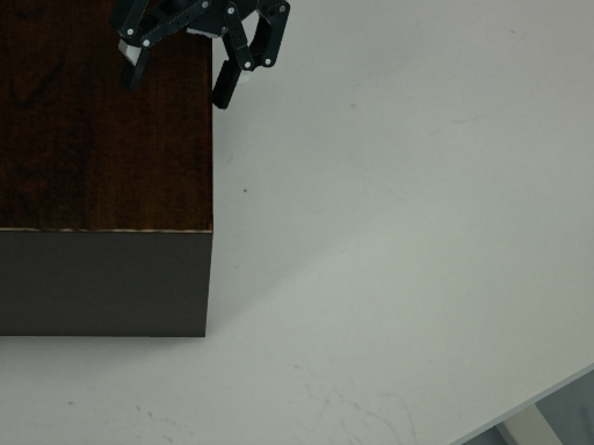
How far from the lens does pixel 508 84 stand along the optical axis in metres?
2.032

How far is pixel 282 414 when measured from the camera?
73.26 inches

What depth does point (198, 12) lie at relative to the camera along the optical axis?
1.716 m

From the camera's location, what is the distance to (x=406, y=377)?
74.22 inches

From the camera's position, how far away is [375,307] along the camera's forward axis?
6.280 ft

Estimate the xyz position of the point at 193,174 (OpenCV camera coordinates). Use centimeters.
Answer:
(-8.5, -3.9, 172.8)

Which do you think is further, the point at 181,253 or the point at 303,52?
the point at 303,52

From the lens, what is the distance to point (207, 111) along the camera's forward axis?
5.759 ft

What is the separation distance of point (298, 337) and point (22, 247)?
0.297 metres

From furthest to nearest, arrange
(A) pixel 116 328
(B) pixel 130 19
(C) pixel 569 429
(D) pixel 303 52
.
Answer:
(C) pixel 569 429 > (D) pixel 303 52 > (A) pixel 116 328 > (B) pixel 130 19

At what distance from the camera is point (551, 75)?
6.690 ft

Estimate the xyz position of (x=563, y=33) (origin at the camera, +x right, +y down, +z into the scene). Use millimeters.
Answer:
(259, -184, 2062)

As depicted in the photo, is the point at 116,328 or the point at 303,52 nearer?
the point at 116,328

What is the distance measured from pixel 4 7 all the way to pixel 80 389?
0.340 metres

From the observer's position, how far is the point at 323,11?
6.740ft

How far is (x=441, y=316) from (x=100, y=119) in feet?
1.240

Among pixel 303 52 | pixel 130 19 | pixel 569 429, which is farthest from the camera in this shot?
pixel 569 429

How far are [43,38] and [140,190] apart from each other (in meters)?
0.165

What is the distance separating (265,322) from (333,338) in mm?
63

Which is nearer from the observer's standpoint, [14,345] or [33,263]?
[33,263]

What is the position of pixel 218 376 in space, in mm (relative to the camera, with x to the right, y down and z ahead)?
(-69, 136, 1873)

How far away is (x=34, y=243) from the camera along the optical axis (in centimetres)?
171.4

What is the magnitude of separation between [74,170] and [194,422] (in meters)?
0.268
